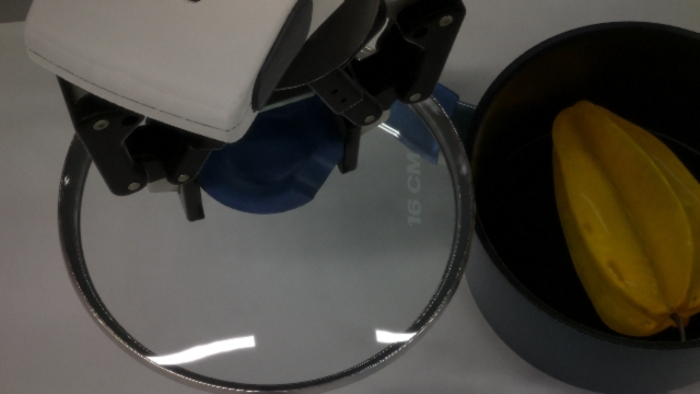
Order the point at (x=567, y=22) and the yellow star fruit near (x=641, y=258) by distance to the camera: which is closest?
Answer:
The yellow star fruit near (x=641, y=258)
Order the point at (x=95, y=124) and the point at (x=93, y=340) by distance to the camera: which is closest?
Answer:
The point at (x=95, y=124)
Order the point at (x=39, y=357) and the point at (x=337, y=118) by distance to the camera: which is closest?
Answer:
The point at (x=337, y=118)
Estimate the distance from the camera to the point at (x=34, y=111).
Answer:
About 826 mm
